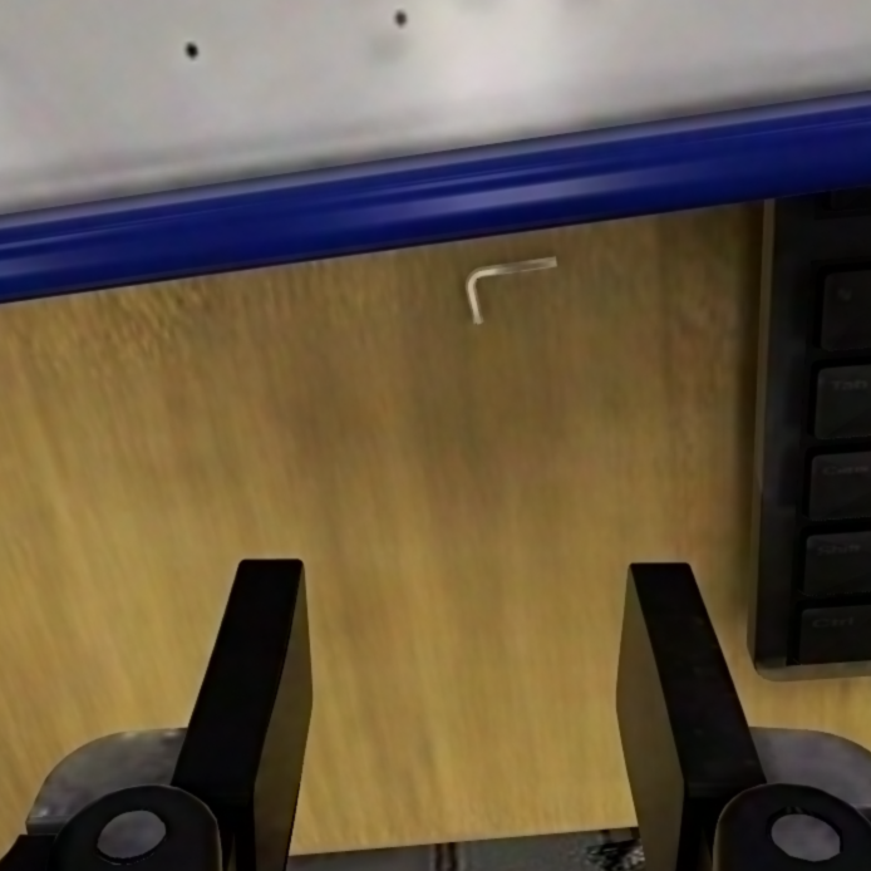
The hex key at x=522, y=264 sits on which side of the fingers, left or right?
right
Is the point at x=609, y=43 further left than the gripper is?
no
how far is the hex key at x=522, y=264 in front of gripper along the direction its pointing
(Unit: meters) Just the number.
0.118
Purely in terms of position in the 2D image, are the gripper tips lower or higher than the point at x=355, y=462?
lower
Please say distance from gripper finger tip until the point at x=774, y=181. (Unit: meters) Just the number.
0.063
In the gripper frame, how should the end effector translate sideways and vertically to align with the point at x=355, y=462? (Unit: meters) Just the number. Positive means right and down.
[-0.024, 0.037]
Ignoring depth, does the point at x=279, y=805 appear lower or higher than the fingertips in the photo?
lower
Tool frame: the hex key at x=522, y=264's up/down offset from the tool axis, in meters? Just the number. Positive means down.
-0.011
